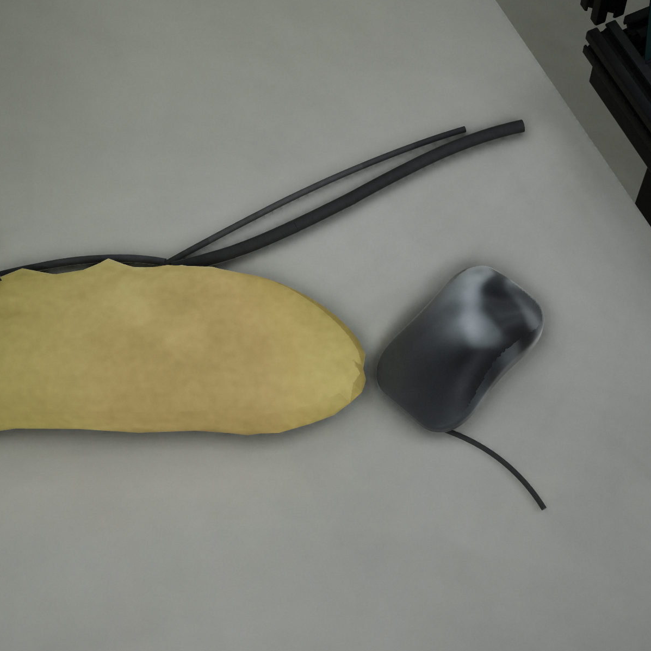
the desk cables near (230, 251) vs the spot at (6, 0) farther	The spot at (6, 0).
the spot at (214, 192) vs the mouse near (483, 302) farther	The spot at (214, 192).
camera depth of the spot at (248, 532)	56.2 cm.
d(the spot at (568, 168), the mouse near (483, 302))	12.8 cm.
